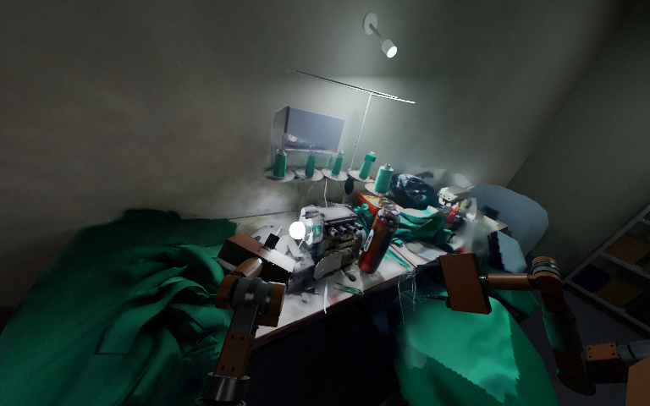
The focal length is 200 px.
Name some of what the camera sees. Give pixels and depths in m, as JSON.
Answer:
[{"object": "reddish-brown bottle", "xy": [386, 235], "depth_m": 0.713}, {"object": "green thread cone", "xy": [278, 172], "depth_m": 0.860}]

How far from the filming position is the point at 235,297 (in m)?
0.281

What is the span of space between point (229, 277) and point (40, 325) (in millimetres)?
490

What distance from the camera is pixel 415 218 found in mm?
1104

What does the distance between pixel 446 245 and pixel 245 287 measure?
1.122 m

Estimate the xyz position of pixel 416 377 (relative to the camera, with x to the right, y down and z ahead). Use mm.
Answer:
(306, 583, 674)

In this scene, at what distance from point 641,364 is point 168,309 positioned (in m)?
0.863

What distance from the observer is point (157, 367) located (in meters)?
0.395

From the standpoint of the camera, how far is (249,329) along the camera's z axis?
0.264 meters

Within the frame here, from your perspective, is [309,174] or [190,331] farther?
[309,174]

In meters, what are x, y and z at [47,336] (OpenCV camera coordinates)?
(-0.549, 0.264, 0.400)

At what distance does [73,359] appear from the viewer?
36.4 centimetres

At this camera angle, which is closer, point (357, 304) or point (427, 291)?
point (427, 291)

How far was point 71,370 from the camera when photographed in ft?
1.165

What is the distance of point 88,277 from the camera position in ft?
1.643

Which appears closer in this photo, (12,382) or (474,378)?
(12,382)

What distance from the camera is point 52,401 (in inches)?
13.25

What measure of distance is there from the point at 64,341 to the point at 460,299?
0.907m
